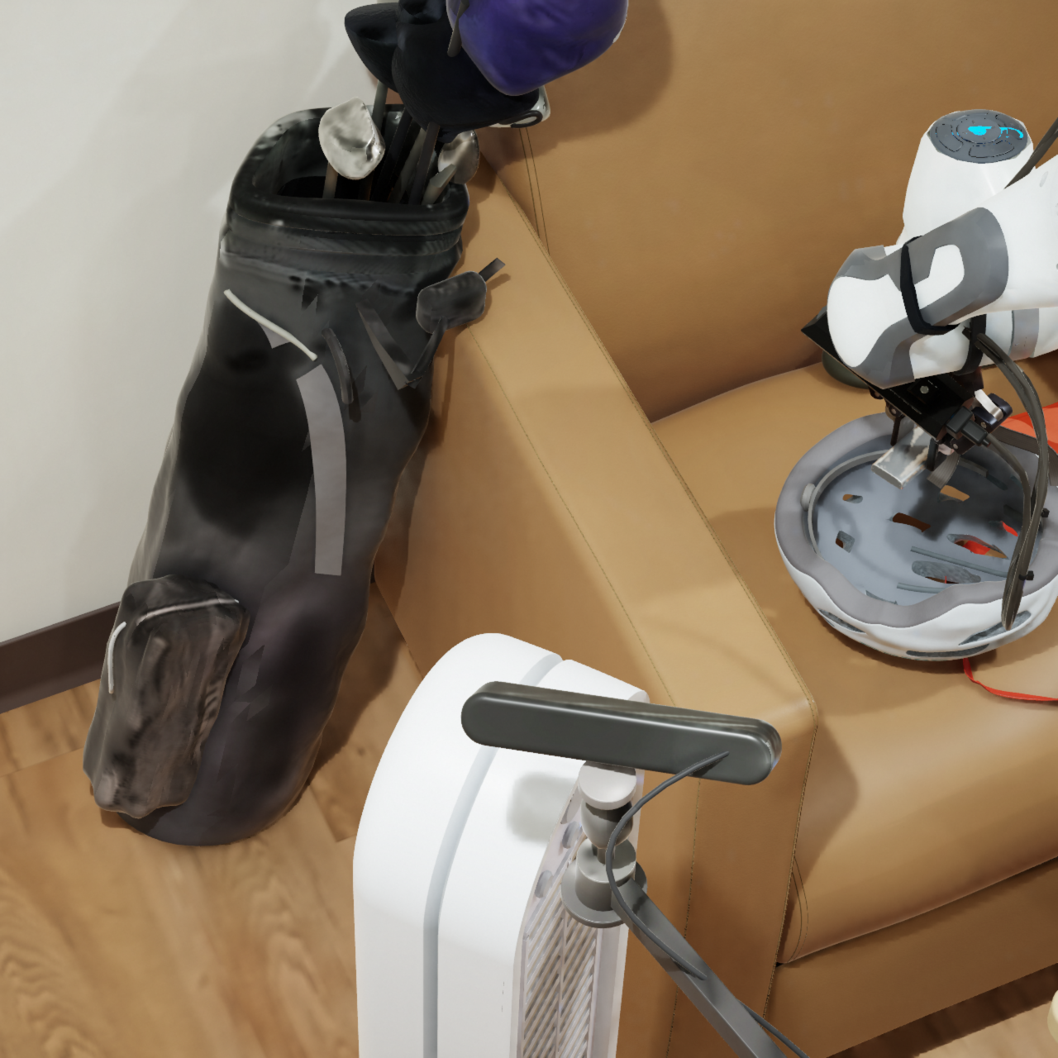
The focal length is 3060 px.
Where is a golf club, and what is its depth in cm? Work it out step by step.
Pixel: (548, 43)
Edge pixels: (443, 11), (526, 112)
Span in the image = sqrt((526 - 443)^2 + (112 - 11)^2) = 131 px
True span: about 10.1 cm
Depth = focal length * true span / span in the image = 3060 * 10.1 / 131 = 235.9 cm
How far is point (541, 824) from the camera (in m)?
1.813
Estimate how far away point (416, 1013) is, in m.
1.951
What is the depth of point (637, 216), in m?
2.617
